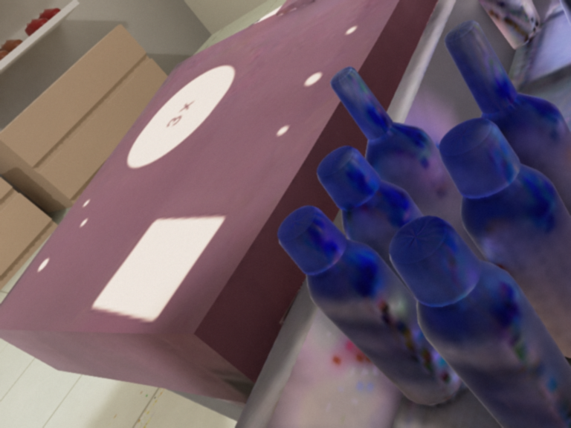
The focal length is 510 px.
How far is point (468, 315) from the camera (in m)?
0.108
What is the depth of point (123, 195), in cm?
35.6
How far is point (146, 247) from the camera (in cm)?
27.4
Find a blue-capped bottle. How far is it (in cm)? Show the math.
Location: (374, 325)
Opposite edges: (342, 332), (398, 278)
Size in pixels = sqrt((398 - 342)**2 + (332 - 278)**2) = 78 px
True size ~ 2.4 cm
Distance = focal length * true size / size in pixels = 510 * 2.4 / 78 = 15.7 cm
